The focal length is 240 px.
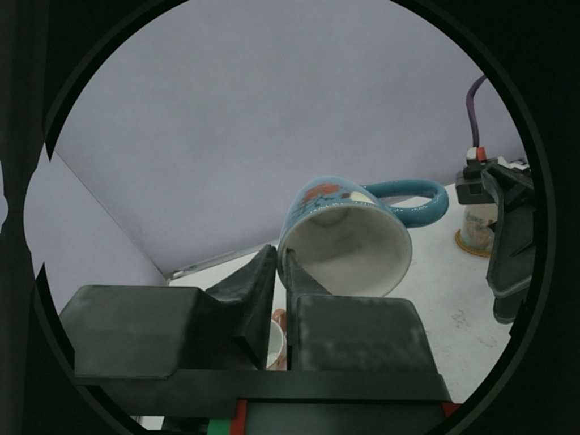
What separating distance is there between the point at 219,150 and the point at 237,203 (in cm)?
14.7

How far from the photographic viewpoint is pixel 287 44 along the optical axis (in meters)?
0.467

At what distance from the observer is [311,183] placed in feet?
0.609

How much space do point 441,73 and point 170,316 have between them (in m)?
0.744

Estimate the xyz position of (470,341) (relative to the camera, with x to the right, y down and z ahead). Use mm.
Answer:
(302, 207, 397)

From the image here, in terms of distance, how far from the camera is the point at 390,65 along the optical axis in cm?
53.1

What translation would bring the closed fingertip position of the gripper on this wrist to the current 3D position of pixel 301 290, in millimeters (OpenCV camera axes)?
(10, 11, -62)

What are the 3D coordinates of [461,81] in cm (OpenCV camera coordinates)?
(42.6, -33.8, 58.8)

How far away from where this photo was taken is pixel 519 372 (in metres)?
0.012

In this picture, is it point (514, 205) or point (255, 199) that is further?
point (255, 199)

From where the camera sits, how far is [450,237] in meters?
0.575

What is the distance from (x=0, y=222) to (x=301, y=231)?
1.456ft

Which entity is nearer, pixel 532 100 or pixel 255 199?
pixel 532 100

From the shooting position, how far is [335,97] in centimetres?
54.2

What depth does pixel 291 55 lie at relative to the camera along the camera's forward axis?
47.8 centimetres

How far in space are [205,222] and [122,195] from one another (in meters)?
0.198

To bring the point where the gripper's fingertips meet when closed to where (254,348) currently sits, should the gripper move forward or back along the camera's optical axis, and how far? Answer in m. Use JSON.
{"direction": "back", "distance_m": 0.073}

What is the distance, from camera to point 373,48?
504 mm

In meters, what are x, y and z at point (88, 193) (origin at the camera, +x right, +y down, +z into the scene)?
(-0.448, -0.053, 0.526)

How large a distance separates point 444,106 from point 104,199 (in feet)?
2.850

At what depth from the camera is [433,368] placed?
35 millimetres

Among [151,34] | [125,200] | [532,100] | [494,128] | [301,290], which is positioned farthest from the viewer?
[494,128]

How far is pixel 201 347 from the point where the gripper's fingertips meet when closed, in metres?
0.109

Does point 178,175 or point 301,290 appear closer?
point 301,290

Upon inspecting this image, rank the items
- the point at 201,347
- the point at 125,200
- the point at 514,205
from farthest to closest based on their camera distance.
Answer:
the point at 125,200, the point at 514,205, the point at 201,347

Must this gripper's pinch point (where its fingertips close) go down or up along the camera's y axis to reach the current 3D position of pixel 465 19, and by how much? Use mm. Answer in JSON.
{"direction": "up", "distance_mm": 26}

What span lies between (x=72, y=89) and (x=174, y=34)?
21.76 inches
